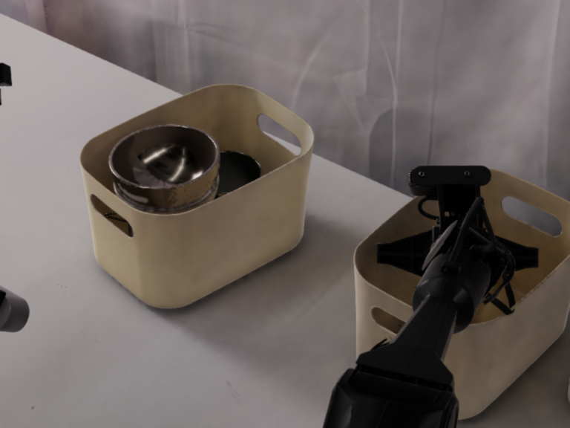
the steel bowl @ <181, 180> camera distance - 6.1 feet
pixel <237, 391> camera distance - 5.8 feet
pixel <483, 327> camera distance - 5.3 feet
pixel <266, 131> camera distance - 7.3 feet
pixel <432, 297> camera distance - 4.8 feet
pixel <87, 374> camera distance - 5.8 feet
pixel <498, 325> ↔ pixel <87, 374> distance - 1.4 feet
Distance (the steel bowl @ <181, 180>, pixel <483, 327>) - 1.3 feet
